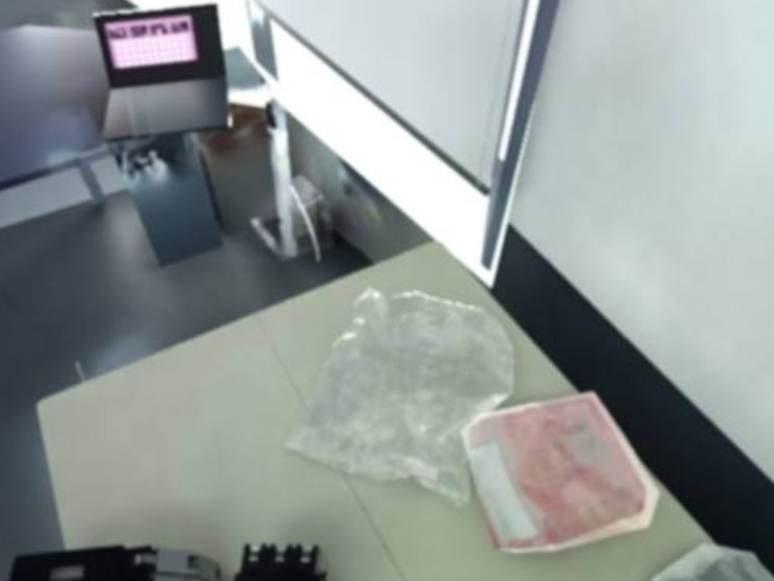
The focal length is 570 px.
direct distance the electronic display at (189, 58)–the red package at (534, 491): 1.49m
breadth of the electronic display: 0.34m
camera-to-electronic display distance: 1.66m
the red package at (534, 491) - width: 0.23m
